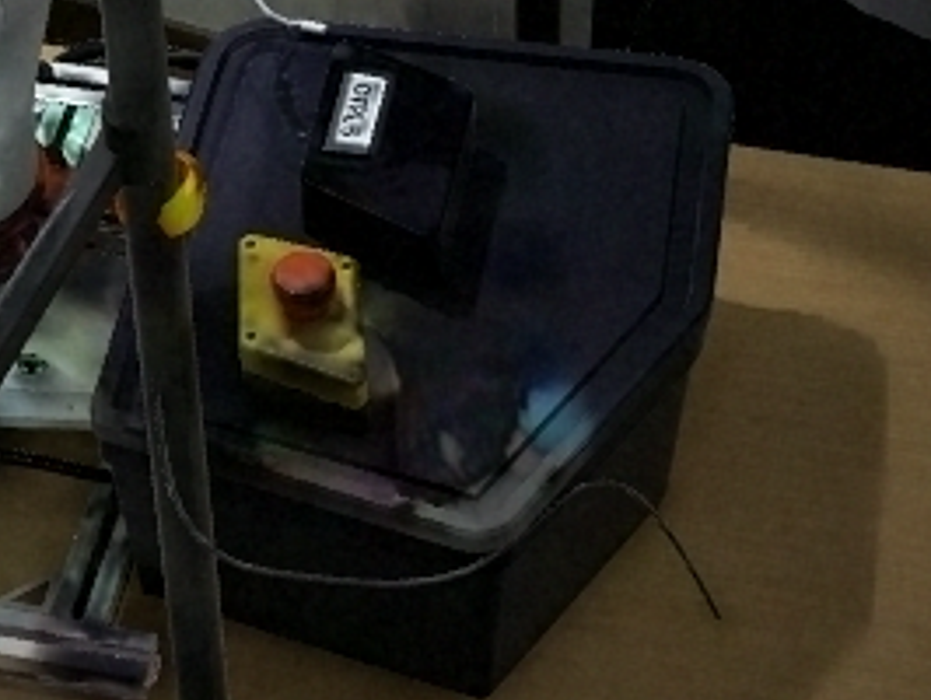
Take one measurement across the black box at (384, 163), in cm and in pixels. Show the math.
Real span ≈ 10.2 cm
Endpoints: (308, 143), (465, 185)
Span in pixels = sqrt((465 - 308)^2 + (185 - 143)^2) = 163 px
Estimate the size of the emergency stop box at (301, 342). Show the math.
Real span ≈ 10.8 cm
Endpoints: (294, 245), (307, 419)
Span in pixels = sqrt((307 - 294)^2 + (419 - 245)^2) = 174 px
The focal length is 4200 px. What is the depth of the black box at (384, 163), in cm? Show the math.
Distance = focal length * real span / span in pixels = 4200 * 10.2 / 163 = 262.8 cm
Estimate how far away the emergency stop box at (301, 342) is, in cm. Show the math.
Distance = focal length * real span / span in pixels = 4200 * 10.8 / 174 = 260.7 cm
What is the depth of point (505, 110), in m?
2.737
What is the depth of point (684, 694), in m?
2.652
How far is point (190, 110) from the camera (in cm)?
276.1
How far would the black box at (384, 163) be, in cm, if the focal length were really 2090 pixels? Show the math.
Distance = focal length * real span / span in pixels = 2090 * 10.2 / 163 = 130.8 cm
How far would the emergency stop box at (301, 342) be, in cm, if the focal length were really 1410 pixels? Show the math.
Distance = focal length * real span / span in pixels = 1410 * 10.8 / 174 = 87.5 cm
